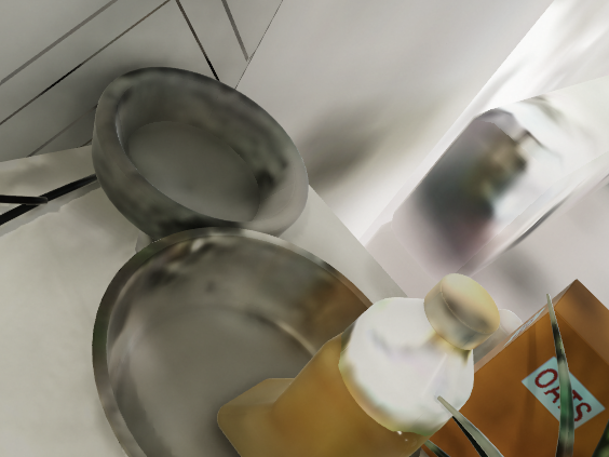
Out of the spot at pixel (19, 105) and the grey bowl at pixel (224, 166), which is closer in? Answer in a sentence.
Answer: The spot at pixel (19, 105) is closer.
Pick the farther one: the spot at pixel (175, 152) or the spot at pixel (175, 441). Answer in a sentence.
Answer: It's the spot at pixel (175, 152).
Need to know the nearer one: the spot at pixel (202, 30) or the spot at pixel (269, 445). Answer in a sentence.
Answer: The spot at pixel (269, 445) is closer.
